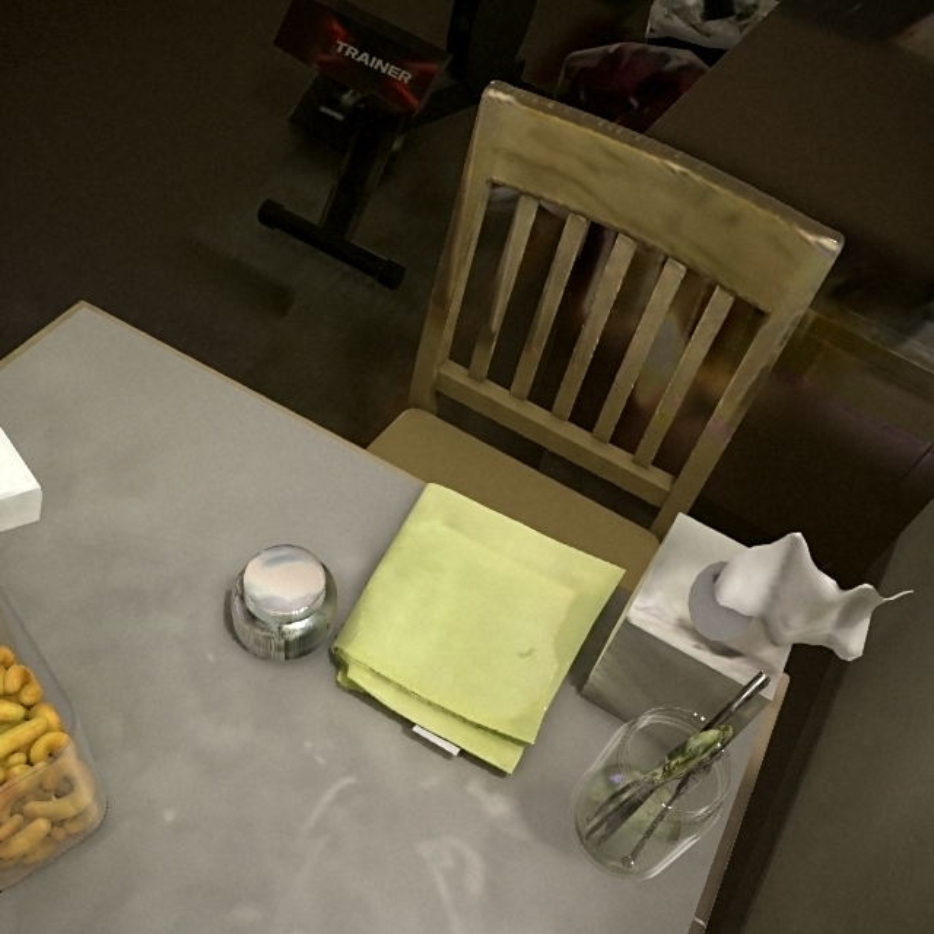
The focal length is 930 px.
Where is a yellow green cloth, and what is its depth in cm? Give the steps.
Pixel: (441, 634)
Edges: (373, 574), (564, 675)
Size in pixels = √((564 − 373)² + (675 − 574)²) = 216 px
Actual size ≈ 17.1 cm
Depth = focal length × actual size ÷ size in pixels = 930 × 17.1 ÷ 216 = 73.6 cm
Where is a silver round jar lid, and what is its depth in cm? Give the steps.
Pixel: (295, 574)
Edges: (244, 583), (325, 583)
Size in pixels = 325 − 244 = 81 px
Actual size ≈ 6.0 cm
Depth = focal length × actual size ÷ size in pixels = 930 × 6.0 ÷ 81 = 68.9 cm
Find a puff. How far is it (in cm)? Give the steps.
Pixel: (22, 674)
Edges: (5, 674), (41, 696)
Size in pixels = √((41 − 5)² + (696 − 674)²) = 42 px
Actual size ≈ 2.9 cm
Depth = focal length × actual size ÷ size in pixels = 930 × 2.9 ÷ 42 = 64.2 cm
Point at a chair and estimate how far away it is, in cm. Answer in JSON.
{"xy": [794, 256], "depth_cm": 95.9}
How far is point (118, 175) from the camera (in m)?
2.21
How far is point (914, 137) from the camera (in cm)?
144.9
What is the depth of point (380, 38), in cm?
182.7
